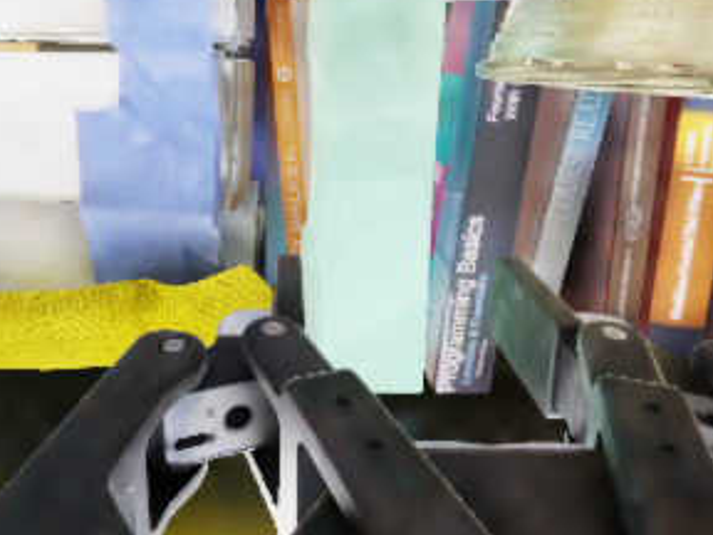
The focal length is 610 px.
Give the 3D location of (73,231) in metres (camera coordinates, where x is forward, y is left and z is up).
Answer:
(0.294, 0.147, 0.020)

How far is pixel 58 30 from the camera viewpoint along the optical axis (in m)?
0.233

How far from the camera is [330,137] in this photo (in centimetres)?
18.9

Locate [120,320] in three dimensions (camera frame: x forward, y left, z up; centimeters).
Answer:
(24.1, 9.7, -1.9)

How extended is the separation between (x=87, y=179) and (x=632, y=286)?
297 millimetres

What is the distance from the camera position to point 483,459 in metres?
0.097

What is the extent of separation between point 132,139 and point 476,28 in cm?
20.2

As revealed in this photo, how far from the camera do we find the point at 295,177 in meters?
0.285

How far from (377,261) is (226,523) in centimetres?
26.2

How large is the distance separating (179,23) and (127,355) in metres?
0.169

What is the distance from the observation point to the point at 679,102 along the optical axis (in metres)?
0.345

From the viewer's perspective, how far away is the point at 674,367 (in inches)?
5.11

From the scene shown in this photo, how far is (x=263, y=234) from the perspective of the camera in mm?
311

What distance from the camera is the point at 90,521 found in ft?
0.251

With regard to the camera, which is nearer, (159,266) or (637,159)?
(159,266)

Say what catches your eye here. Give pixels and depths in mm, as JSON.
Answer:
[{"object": "green block", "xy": [382, 221], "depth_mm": 202}]
